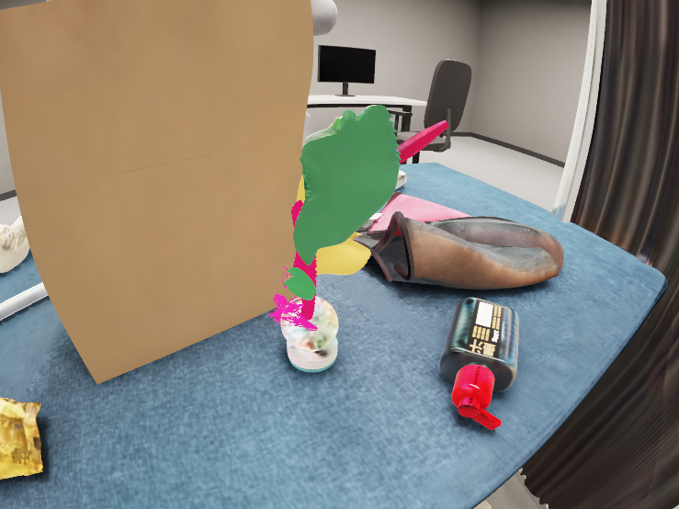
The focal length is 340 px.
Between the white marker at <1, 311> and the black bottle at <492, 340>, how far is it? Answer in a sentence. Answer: That's roughly 46.4 cm.
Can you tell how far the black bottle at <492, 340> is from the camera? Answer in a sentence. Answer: The black bottle at <492, 340> sits about 21.5 cm away.
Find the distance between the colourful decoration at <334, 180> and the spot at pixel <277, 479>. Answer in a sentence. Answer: That's roughly 16.4 cm.
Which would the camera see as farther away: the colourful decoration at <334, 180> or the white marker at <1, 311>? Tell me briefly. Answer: the white marker
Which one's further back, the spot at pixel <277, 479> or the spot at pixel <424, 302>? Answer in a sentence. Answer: The spot at pixel <424, 302>, it's more distant.
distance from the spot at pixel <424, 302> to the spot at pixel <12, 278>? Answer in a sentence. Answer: That's roughly 51.0 cm.
